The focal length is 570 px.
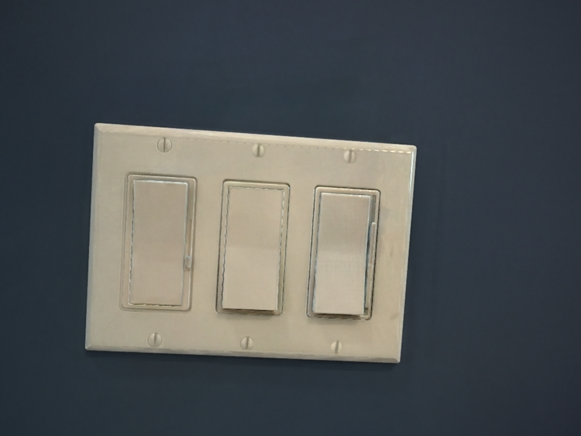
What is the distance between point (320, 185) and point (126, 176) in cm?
9.5

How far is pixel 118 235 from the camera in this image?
27.8 cm

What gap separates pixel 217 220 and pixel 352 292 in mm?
77

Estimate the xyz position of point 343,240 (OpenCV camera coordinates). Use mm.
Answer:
(27, 11, 285)

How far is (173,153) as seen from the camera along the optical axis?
0.910ft

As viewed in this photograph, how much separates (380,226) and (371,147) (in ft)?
0.132

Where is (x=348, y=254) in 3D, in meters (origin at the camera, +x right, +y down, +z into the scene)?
(0.029, 0.018, 0.285)

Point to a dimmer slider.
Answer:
(370, 248)

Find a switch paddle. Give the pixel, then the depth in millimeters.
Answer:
[345, 280], 285 millimeters

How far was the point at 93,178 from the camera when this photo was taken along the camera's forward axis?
27.8 centimetres

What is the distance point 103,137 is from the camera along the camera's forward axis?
27.5 centimetres

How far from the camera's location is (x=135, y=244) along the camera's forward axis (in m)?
0.278

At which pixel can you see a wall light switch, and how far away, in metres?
(104, 315), 0.281 metres

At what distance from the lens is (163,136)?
277 millimetres

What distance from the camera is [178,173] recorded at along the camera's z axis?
27.8cm

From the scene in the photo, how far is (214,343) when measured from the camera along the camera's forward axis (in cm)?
28.6
